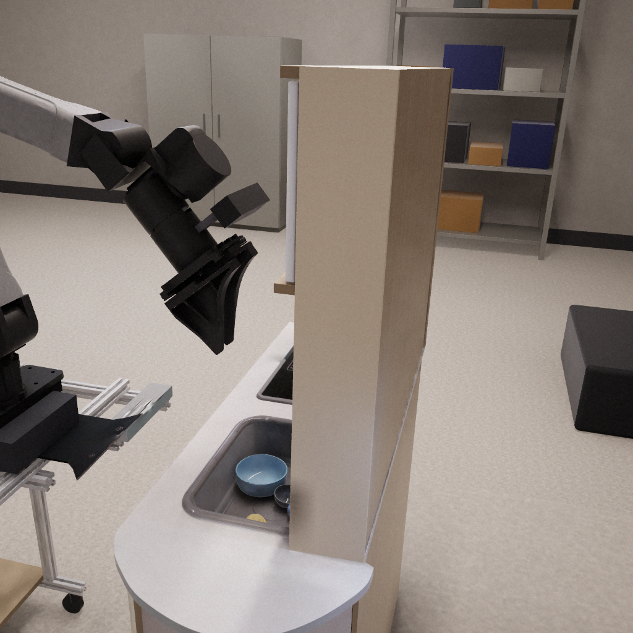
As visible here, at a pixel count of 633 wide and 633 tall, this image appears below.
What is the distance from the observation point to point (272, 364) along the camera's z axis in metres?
1.14

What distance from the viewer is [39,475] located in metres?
0.90

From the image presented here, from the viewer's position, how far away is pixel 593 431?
2.07 meters

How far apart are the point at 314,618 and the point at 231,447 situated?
0.32 m

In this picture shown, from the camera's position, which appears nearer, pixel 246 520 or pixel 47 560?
pixel 246 520

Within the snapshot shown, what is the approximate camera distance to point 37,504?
4.129 feet

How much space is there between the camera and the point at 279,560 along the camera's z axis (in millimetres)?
692

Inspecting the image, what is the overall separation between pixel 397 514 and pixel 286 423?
30.2 centimetres

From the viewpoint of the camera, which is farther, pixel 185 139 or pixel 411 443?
pixel 411 443

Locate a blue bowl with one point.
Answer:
(261, 476)

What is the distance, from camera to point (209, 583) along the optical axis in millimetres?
660

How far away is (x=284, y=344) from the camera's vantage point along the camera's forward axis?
4.003 ft

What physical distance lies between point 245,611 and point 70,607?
2.939 ft

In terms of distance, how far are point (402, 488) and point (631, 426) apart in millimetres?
1198

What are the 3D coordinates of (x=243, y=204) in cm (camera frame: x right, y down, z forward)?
(-7.7, -11.8, 69.2)

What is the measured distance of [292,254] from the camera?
59.7 cm

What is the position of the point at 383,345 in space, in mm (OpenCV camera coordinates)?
(66, 28, 647)

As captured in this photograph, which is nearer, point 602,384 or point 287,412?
point 287,412
